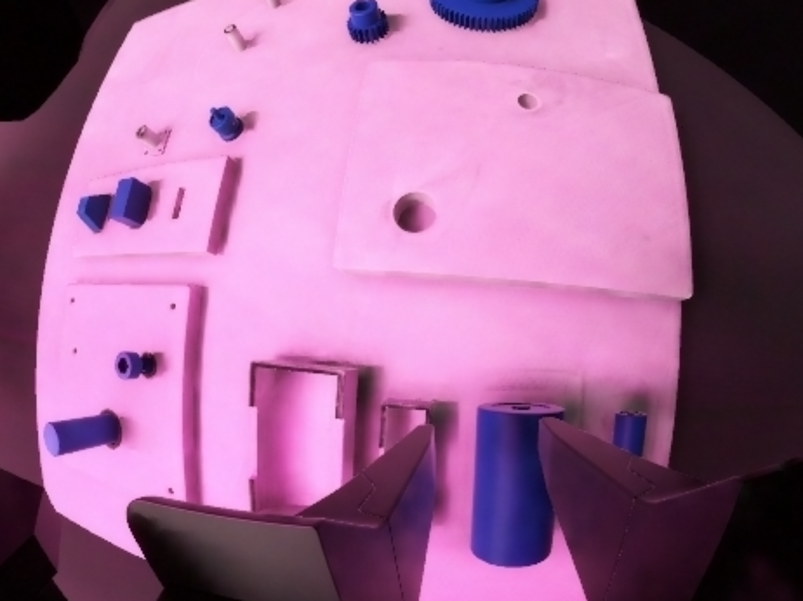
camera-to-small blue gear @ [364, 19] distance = 6.0 inches.
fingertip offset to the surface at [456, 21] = 0.2 inches left, 7.0 inches up, 4.1 inches forward.
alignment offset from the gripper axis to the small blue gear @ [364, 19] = 2.1 inches left, 6.8 inches up.
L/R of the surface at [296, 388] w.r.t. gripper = Left.
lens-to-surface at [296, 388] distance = 6.1 inches.
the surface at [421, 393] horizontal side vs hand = Left.
